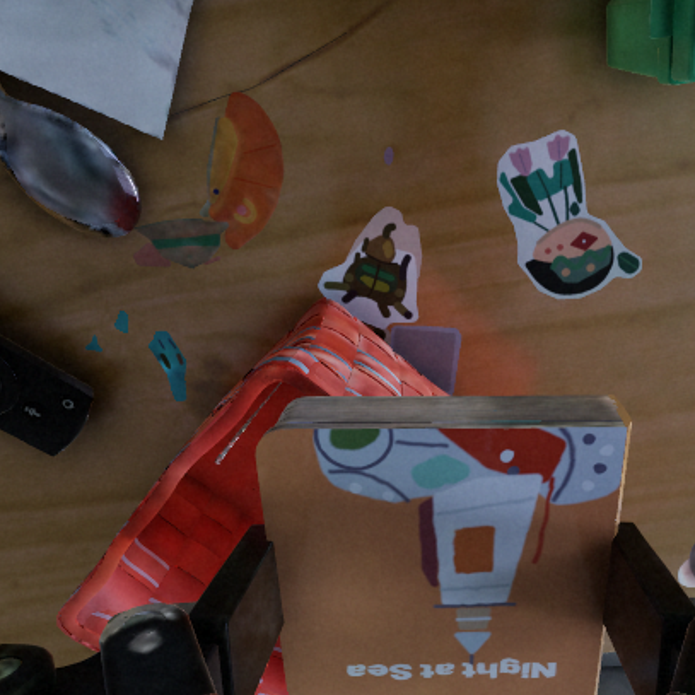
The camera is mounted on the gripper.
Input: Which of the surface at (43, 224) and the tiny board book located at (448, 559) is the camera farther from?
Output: surface at (43, 224)
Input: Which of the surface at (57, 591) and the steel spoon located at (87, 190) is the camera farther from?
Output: surface at (57, 591)
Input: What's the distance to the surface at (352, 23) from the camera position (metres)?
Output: 0.197
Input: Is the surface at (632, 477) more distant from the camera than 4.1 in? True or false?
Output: true
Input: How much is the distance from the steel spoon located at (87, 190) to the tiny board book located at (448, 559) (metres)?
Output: 0.175
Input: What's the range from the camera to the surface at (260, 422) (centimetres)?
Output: 25.9
